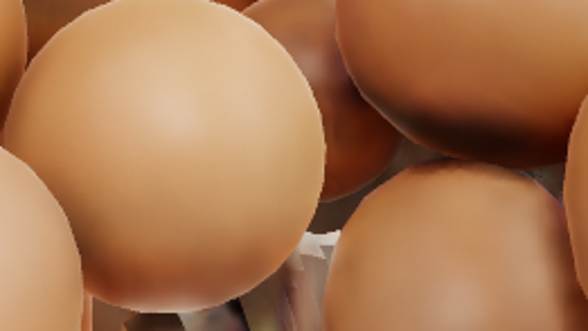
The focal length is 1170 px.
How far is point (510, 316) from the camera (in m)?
0.158
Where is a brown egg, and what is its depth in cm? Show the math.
Position in the image: (118, 95)
Endpoints: (97, 8), (252, 287)
Size in the image = √((252 - 97)² + (287 - 8)²) = 319 px
Physical size ≈ 4.1 cm
Depth = focal length × physical size / size in the image = 1170 × 4.1 / 319 = 15.0 cm
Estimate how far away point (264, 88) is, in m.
0.143
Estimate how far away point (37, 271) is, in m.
0.124
